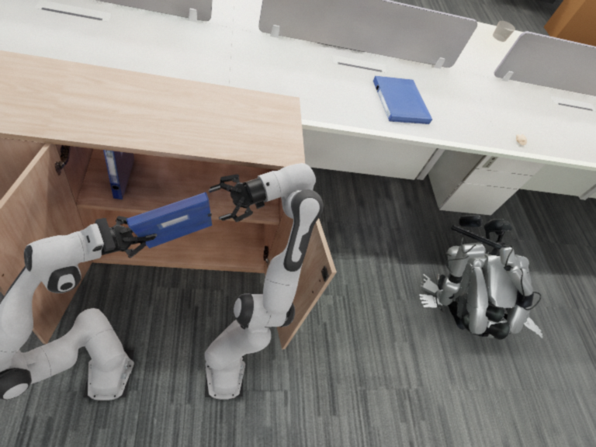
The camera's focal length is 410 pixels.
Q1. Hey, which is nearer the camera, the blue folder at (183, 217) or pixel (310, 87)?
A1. blue folder at (183, 217)

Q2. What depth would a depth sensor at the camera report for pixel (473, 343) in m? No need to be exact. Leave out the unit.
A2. 2.3

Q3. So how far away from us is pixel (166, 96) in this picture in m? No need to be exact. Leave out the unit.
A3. 1.6

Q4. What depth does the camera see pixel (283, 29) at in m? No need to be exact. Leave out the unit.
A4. 2.2

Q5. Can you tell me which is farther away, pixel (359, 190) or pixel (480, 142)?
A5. pixel (359, 190)

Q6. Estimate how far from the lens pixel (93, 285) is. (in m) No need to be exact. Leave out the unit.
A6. 2.0

